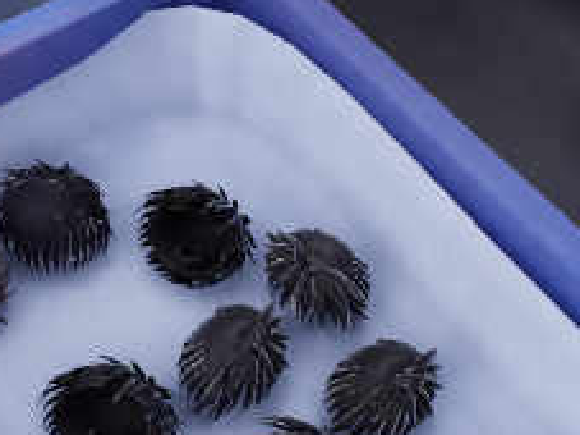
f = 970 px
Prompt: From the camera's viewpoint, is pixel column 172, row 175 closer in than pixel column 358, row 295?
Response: no

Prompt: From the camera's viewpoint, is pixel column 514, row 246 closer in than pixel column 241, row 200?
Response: yes

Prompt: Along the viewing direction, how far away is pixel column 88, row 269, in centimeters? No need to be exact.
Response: approx. 49 centimeters

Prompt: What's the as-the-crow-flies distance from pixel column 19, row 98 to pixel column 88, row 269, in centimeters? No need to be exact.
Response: approx. 9 centimeters

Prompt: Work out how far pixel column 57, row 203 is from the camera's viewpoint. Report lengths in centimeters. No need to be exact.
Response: approx. 46 centimeters

